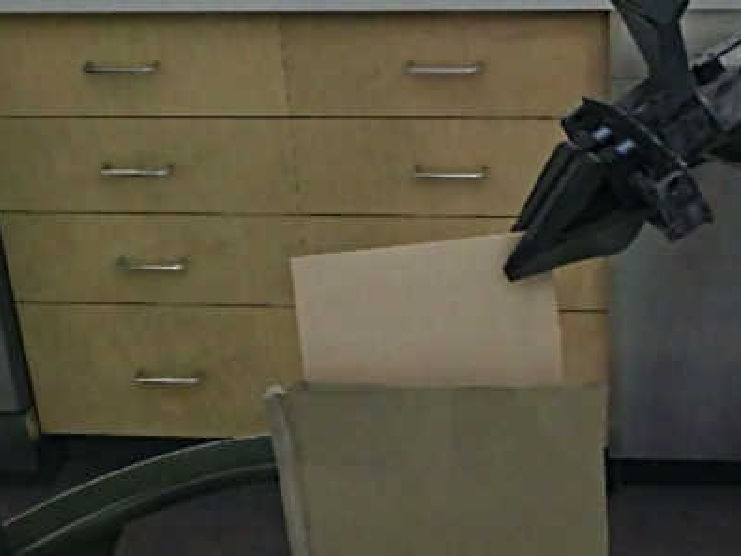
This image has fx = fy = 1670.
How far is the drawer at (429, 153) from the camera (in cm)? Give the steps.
True size ≈ 15.1 cm
Edge pixels: (429, 116), (429, 216)
Apparent size = 216 - 116 = 100 px
Distance from the camera = focal length × true size / apparent size = 1670 × 15.1 / 100 = 252.2 cm
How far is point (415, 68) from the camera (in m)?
2.325
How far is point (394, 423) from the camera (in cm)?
97.5
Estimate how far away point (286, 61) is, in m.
2.372
